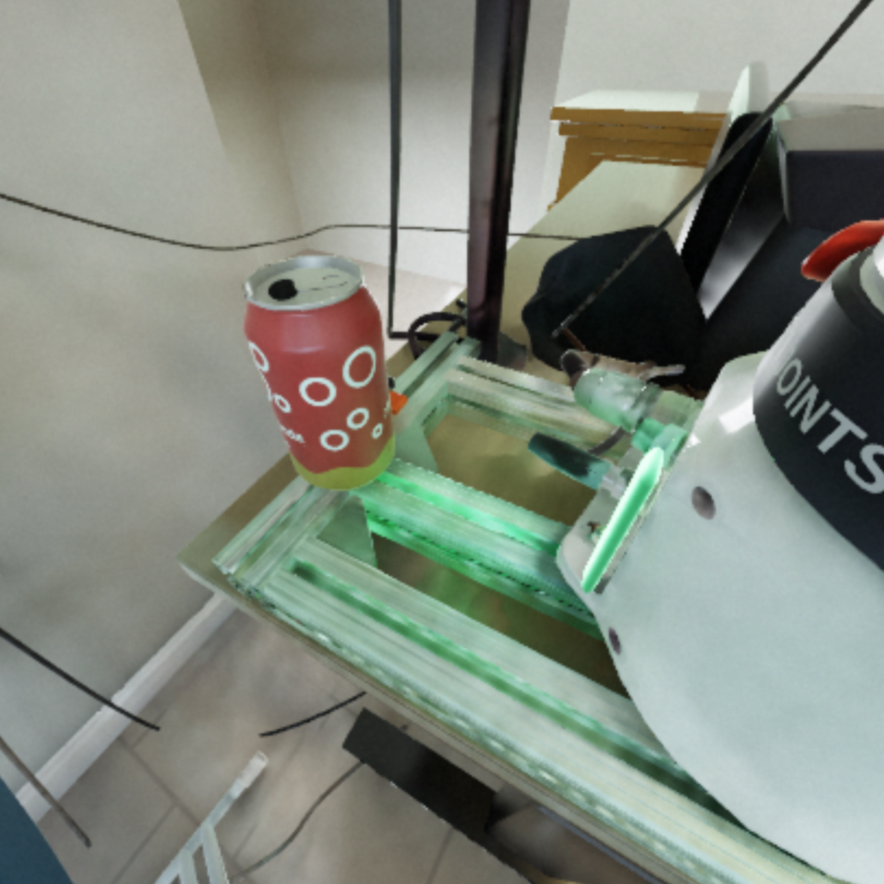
Query: Am I right that the red can is wider than 4 cm? Return a boolean.
Result: true
Query: For this image, determine the depth of the red can. Report lengths in centimetres. Number only.
Result: 17.5
Query: What's the real length of the red can, longest dimension (centimetres)? Number only.
Result: 12.4
